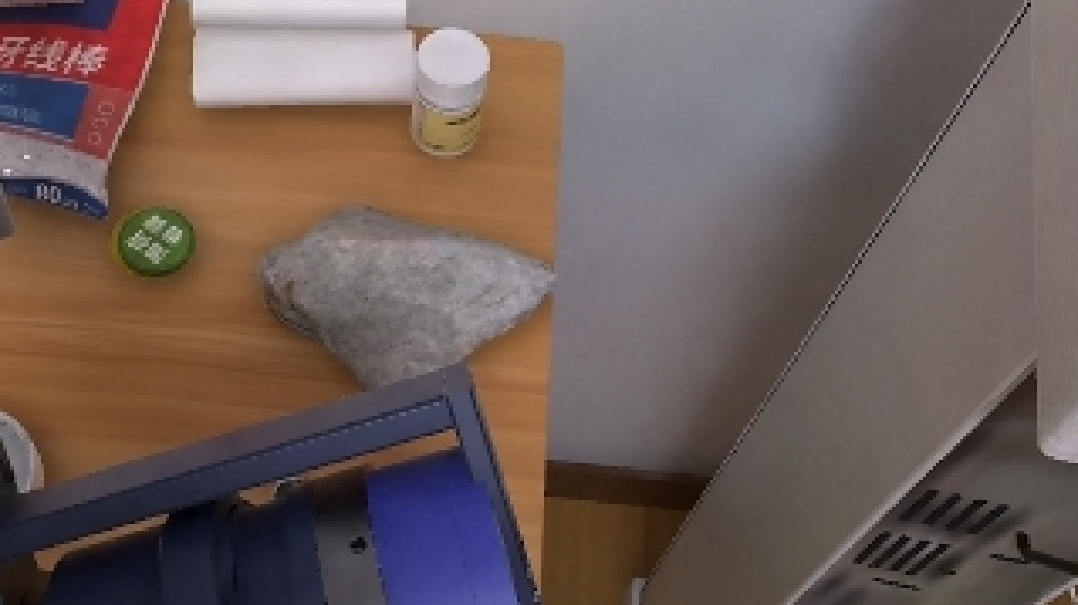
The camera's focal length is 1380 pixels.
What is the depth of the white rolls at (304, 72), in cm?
79.4
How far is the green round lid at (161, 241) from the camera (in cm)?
70.8
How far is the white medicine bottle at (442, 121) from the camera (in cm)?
74.1
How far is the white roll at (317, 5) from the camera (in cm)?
77.0
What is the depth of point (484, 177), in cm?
76.3
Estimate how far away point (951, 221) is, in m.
0.615
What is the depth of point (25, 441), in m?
0.631
